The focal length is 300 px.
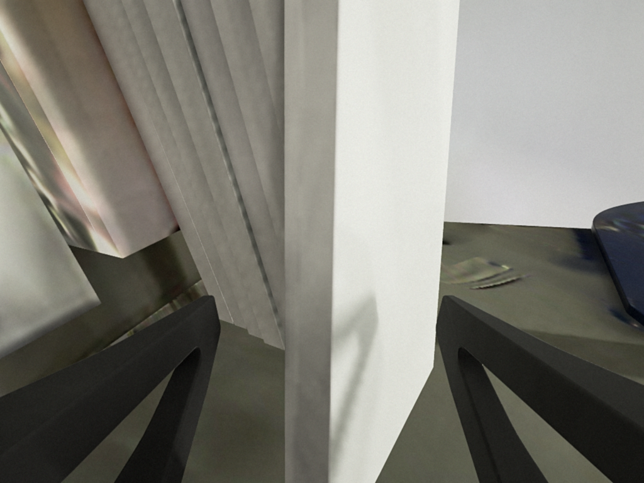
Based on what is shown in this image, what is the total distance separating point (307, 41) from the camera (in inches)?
2.73

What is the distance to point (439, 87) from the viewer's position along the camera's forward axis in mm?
143

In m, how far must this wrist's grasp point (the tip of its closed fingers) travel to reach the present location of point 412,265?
0.057

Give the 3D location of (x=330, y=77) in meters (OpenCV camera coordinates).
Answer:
(0.002, -0.037, 0.067)

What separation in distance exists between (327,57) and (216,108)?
2.46 inches

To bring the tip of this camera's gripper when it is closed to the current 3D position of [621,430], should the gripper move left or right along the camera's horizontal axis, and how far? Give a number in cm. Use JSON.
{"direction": "right", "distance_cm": 3.6}

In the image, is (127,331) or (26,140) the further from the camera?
(127,331)

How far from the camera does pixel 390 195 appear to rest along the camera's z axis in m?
0.100

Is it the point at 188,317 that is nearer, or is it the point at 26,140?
the point at 188,317

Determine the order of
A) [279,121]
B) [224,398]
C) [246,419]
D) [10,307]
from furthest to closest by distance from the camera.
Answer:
[224,398], [246,419], [10,307], [279,121]

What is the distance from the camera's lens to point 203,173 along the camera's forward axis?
13.5cm

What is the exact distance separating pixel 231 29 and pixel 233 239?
3.29 inches

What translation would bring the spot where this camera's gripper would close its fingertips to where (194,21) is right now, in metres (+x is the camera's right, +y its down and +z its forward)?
(-0.045, -0.096, 0.009)

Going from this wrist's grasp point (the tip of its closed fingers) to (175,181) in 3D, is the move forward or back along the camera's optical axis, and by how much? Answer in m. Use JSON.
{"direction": "forward", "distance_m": 0.064}

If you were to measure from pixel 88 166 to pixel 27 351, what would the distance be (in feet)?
1.550

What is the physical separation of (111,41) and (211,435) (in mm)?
361

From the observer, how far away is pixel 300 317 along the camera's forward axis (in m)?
0.079

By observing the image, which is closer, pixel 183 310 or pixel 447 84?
pixel 183 310

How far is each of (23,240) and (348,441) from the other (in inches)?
5.71

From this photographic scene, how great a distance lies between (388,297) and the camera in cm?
10.8

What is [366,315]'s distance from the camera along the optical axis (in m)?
0.091

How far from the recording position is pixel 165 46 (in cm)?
10.8

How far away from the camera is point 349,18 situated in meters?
0.068

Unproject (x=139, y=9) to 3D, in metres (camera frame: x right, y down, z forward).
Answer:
(-0.068, -0.086, 0.110)

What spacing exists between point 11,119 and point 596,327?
21.37 inches

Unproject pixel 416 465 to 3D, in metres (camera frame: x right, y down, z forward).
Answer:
(0.084, 0.200, 0.264)

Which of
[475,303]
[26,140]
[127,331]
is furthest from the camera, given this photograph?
[127,331]
